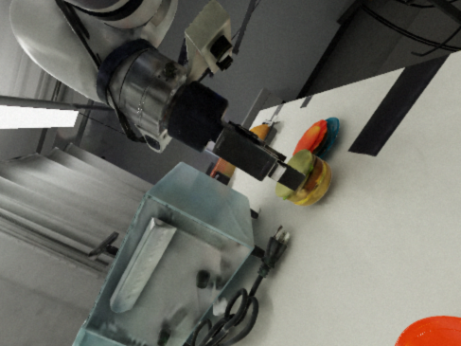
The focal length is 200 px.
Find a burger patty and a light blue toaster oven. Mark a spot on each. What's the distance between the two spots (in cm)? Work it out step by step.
Burger patty: pixel (312, 177), depth: about 23.2 cm
Light blue toaster oven: pixel (191, 271), depth: about 31.0 cm
Offset in the image plane: about 21.3 cm
Depth offset = 31.0 - 23.2 = 7.8 cm
Total distance = sqrt(offset in the image plane^2 + depth offset^2) = sqrt(21.3^2 + 7.8^2) = 22.7 cm
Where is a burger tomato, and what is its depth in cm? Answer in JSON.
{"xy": [315, 136], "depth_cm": 30.3}
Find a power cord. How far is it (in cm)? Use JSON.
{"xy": [268, 259], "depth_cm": 26.8}
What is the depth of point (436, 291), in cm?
11.4
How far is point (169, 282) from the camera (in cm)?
31.9
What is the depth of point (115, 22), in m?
0.20
